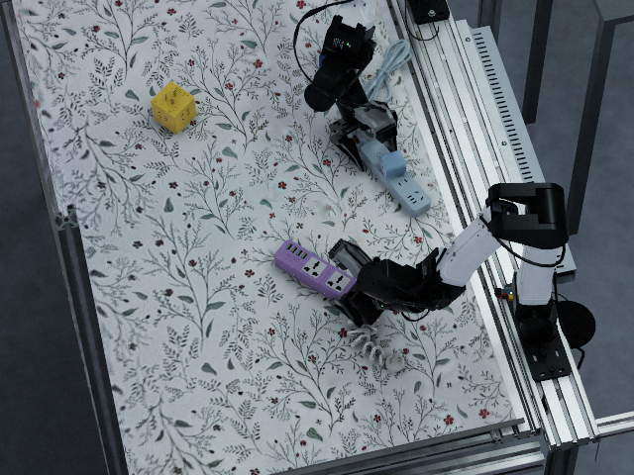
- depth at the blue-grey power strip near (411, 196): 4.36 m
- line length the yellow cube plug adapter near (164, 105) to the purple power strip near (311, 274): 0.44 m
- the yellow cube plug adapter near (164, 105) depth from viewpoint: 4.42 m
